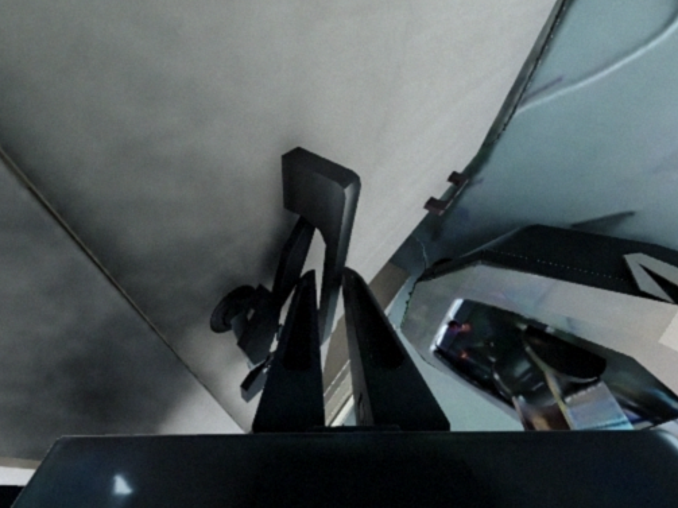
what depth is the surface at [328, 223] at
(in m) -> The depth is 0.088 meters.
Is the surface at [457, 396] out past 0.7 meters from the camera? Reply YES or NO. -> YES
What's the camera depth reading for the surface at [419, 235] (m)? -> 0.898 meters.
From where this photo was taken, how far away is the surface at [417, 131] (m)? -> I'd say 0.196 meters.
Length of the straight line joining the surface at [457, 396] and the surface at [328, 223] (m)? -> About 1.471 meters apart.
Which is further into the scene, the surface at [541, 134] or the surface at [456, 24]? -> That would be the surface at [541, 134].
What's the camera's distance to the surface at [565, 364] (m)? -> Depth: 0.577 meters.
